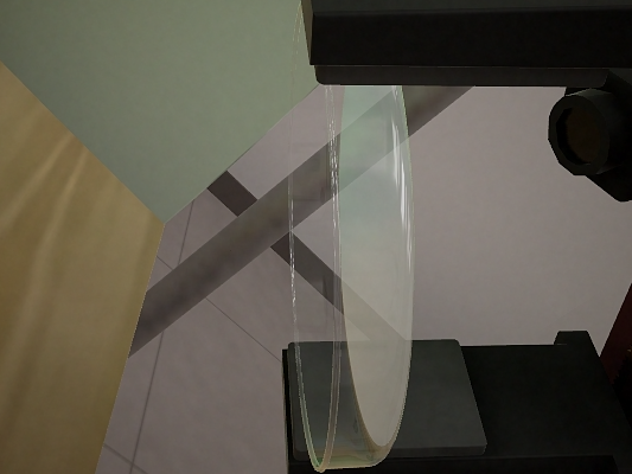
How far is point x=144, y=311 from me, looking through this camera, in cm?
Point x=144, y=311 sits about 41.2 centimetres away.

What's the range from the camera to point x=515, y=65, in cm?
9.6 centimetres, roughly.

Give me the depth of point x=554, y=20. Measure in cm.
I'd say 9.2 centimetres.

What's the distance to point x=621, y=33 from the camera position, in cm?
It's 9.4 centimetres away.

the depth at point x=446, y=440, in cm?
The depth is 14.9 centimetres.

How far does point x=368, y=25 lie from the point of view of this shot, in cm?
Depth: 9.1 centimetres.

